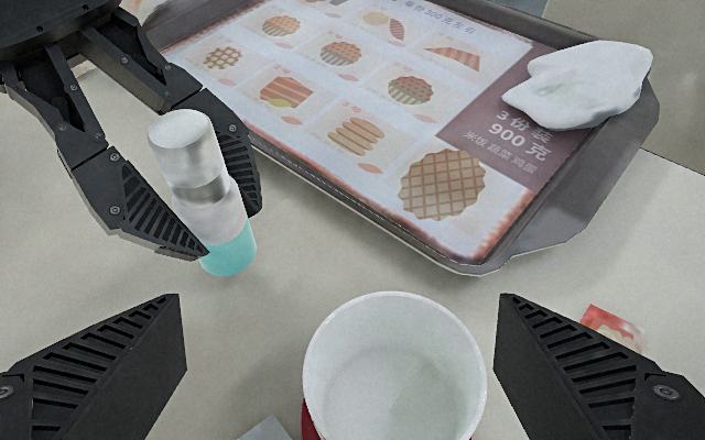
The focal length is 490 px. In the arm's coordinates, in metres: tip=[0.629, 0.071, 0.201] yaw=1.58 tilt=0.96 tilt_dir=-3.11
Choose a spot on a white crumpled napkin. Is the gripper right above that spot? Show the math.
White crumpled napkin: at (610, 88)
Where the gripper would land: (349, 400)
Gap right in the picture ≈ 0.197 m
Gap up in the picture ≈ 0.224 m
Picture right, in the arm's axes = (cos(yaw), sin(yaw)) = (cos(1.58), sin(1.58)) = (-0.009, 1.000)
Picture up, in the arm's axes = (-sin(yaw), cos(yaw)) = (-1.000, -0.009)
Move = gap right × picture right + gap up × picture up = 0.197 × (-0.009, 1.000) + 0.224 × (-1.000, -0.009) = (-0.226, 0.195) m
Goal = tip + move = (0.629, 0.071) + (-0.226, 0.195) = (0.403, 0.266) m
Distance to move = √((-0.226)² + 0.195²) = 0.298 m
Lined up (within 0.02 m)? 0.298 ≥ 0.02, so no
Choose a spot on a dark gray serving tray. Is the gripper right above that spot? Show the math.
Dark gray serving tray: at (605, 157)
Where the gripper would land: (349, 400)
Gap right in the picture ≈ 0.181 m
Gap up in the picture ≈ 0.165 m
Picture right, in the arm's axes = (cos(yaw), sin(yaw)) = (cos(1.58), sin(1.58)) = (-0.009, 1.000)
Picture up, in the arm's axes = (-sin(yaw), cos(yaw)) = (-1.000, -0.009)
Move = gap right × picture right + gap up × picture up = 0.181 × (-0.009, 1.000) + 0.165 × (-1.000, -0.009) = (-0.167, 0.180) m
Goal = tip + move = (0.629, 0.071) + (-0.167, 0.180) = (0.462, 0.251) m
Distance to move = √((-0.167)² + 0.180²) = 0.246 m
Lined up (within 0.02 m)? 0.246 ≥ 0.02, so no
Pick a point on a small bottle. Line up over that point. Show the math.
Small bottle: at (228, 256)
Where the gripper would land: (349, 400)
Gap right in the picture ≈ -0.070 m
Gap up in the picture ≈ 0.074 m
Picture right, in the arm's axes = (cos(yaw), sin(yaw)) = (cos(1.58), sin(1.58)) = (-0.009, 1.000)
Picture up, in the arm's axes = (-sin(yaw), cos(yaw)) = (-1.000, -0.009)
Move = gap right × picture right + gap up × picture up = -0.070 × (-0.009, 1.000) + 0.074 × (-1.000, -0.009) = (-0.073, -0.071) m
Goal = tip + move = (0.629, 0.071) + (-0.073, -0.071) = (0.556, 0.000) m
Distance to move = √((-0.073)² + (-0.071)²) = 0.102 m
Lined up before moving (within 0.02 m)? 0.102 ≥ 0.02, so no
